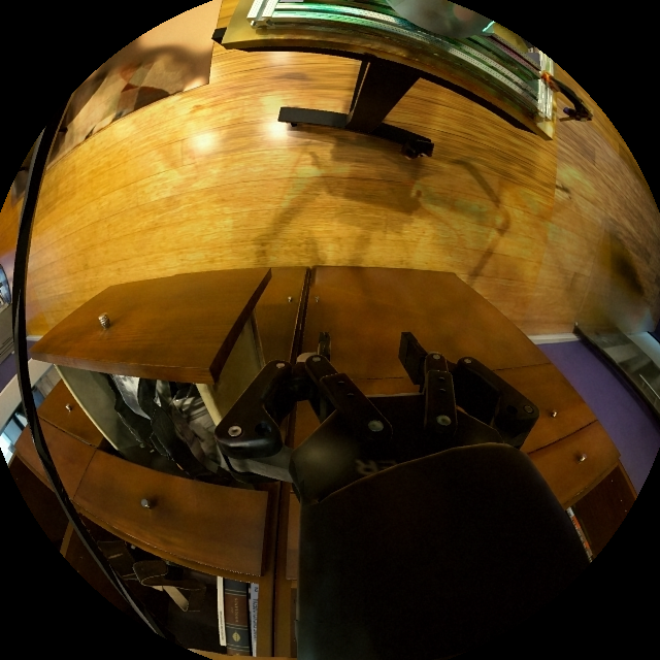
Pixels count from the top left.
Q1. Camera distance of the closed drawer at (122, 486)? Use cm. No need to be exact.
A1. It's about 22 centimeters away.

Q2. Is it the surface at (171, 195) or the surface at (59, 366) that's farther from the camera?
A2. The surface at (171, 195), by depth.

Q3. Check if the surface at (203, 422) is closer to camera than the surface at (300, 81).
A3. Yes

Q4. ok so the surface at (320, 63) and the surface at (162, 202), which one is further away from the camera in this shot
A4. The surface at (162, 202) is farther.

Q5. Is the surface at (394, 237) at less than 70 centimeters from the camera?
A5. No

